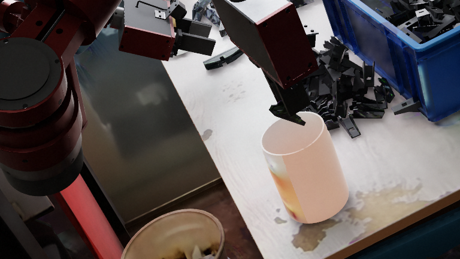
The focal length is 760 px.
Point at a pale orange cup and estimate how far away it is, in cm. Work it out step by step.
Pixel: (300, 154)
Opposite edges: (273, 179), (337, 156)
Size in pixels = sqrt((337 - 273)**2 + (179 - 156)**2) = 68 px
Physical size ~ 8.3 cm
Distance from the camera = focal length * physical size / size in pixels = 760 * 8.3 / 68 = 92.8 cm
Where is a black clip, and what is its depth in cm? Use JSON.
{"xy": [359, 86], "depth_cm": 109.2}
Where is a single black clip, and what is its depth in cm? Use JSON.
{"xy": [278, 113], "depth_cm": 87.6}
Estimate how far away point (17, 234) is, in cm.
123.4
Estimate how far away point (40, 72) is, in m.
0.609
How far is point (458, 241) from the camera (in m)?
0.948
